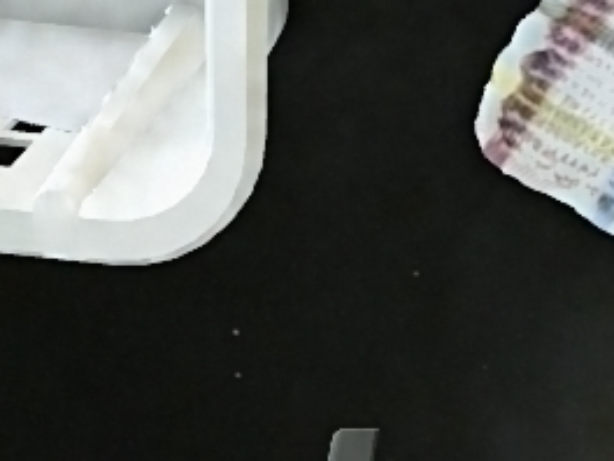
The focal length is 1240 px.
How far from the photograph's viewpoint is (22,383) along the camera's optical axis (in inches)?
18.29

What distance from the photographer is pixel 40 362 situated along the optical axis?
46.0 cm

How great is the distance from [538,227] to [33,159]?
164mm

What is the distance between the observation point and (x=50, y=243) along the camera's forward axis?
30.7 centimetres

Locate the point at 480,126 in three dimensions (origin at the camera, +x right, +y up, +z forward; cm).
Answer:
(5.5, 3.3, 38.9)

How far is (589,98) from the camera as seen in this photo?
381 millimetres

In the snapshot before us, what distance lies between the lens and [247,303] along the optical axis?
43.5 centimetres

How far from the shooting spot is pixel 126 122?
1.103 ft

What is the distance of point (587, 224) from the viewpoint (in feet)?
1.31

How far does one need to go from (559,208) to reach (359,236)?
67mm

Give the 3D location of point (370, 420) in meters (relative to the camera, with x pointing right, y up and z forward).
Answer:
(0.023, -0.068, 0.444)

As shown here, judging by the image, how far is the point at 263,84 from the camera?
288 millimetres

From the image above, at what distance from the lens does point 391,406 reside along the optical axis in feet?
1.44

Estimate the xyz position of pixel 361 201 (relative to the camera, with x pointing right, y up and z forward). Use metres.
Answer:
(0.018, 0.010, 0.412)
